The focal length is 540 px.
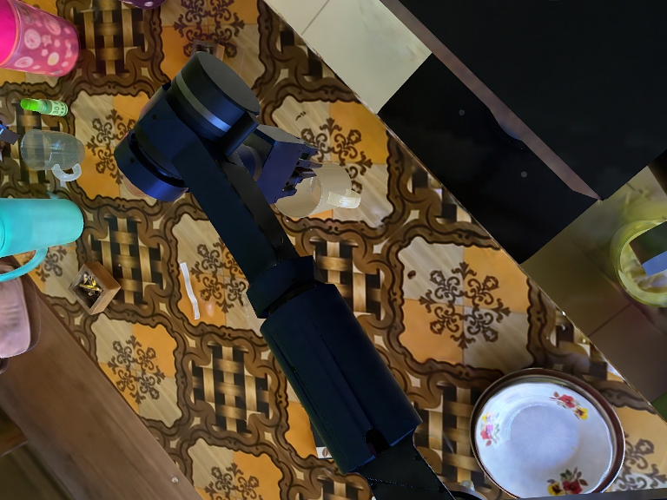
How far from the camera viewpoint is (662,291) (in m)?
1.266

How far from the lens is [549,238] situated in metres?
1.197

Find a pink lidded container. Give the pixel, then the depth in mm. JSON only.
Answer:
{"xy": [44, 54], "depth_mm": 990}

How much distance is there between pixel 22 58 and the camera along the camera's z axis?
0.959 meters

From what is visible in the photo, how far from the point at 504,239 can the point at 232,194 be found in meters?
0.966

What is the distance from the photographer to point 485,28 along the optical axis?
300mm

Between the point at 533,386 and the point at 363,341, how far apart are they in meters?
0.555

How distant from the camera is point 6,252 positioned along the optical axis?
96.1 cm

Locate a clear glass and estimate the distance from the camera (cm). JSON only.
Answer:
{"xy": [69, 149], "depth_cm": 103.8}

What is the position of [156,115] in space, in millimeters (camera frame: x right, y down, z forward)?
(-127, -97, 392)

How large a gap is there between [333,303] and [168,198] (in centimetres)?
17.1

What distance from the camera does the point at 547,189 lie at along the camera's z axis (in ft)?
3.888

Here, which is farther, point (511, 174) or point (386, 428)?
point (511, 174)

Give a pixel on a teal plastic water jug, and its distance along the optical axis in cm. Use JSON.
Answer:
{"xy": [49, 227], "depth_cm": 102.6}

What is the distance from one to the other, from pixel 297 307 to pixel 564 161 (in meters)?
0.176

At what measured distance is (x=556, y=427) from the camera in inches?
32.79

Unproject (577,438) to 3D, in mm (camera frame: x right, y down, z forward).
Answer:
(368, 284, 819)

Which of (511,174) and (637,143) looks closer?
(637,143)

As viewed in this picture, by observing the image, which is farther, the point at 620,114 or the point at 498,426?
the point at 498,426

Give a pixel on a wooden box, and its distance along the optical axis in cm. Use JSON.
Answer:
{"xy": [96, 271], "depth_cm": 108.8}

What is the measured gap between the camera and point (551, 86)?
0.961ft
